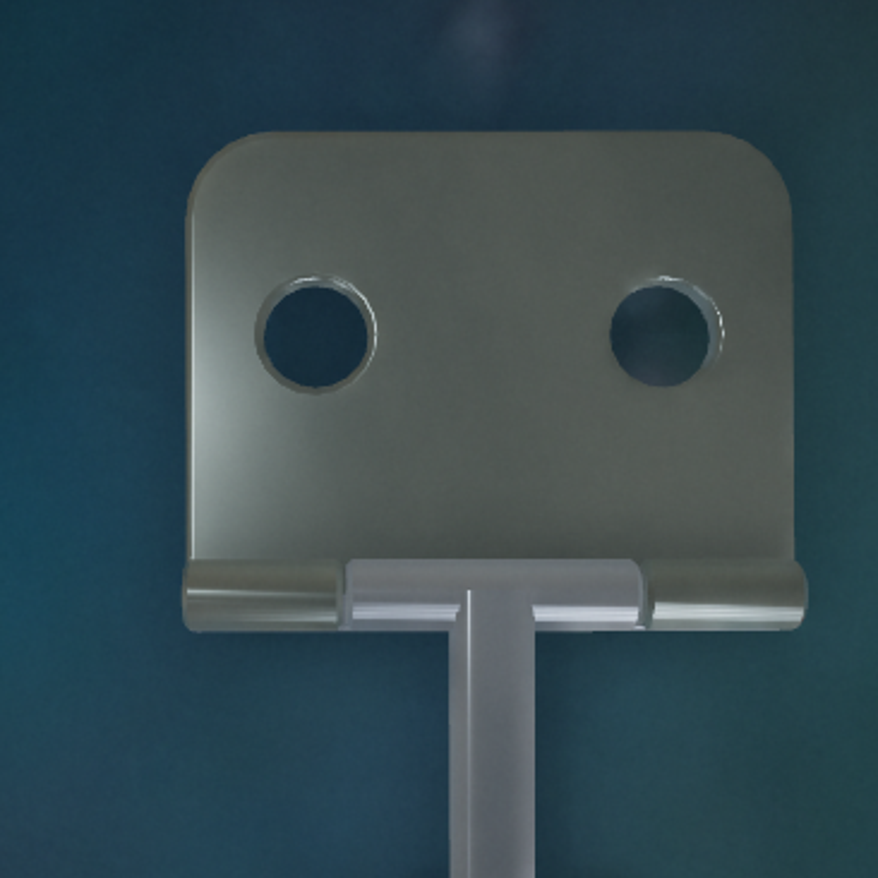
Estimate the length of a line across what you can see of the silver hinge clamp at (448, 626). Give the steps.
Physical size ≈ 5.4 cm
Opposite edges: (187, 626), (795, 626)
Size in the image = 795 − 187 = 608 px
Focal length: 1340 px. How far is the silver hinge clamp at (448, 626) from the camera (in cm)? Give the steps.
Distance = focal length × physical size / size in the image = 1340 × 5.4 / 608 = 11.9 cm
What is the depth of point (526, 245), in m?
0.121
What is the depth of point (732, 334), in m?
0.120
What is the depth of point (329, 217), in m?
0.121
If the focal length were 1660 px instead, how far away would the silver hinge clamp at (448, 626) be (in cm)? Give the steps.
Distance = focal length × physical size / size in the image = 1660 × 5.4 / 608 = 14.7 cm
